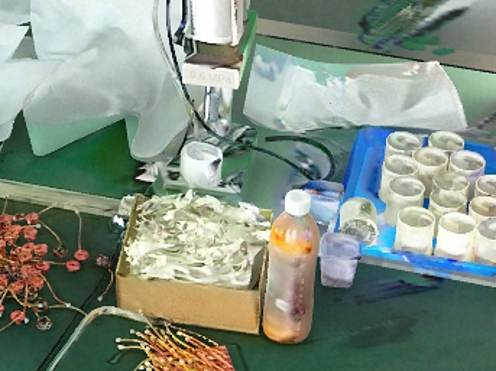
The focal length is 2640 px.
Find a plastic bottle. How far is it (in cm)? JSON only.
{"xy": [291, 233], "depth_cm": 339.6}
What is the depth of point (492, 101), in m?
3.983
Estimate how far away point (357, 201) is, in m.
3.640
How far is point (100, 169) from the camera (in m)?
3.813
